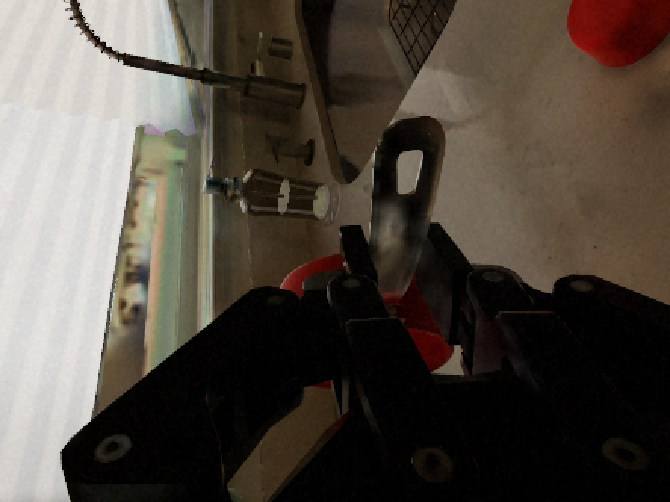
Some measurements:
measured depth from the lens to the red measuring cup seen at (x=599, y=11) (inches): 12.5
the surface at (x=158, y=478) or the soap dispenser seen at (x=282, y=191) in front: surface at (x=158, y=478)
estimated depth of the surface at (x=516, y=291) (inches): 4.8
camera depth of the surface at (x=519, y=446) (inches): 3.3
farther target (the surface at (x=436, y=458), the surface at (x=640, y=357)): surface at (x=640, y=357)
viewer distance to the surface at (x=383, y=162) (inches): 5.3
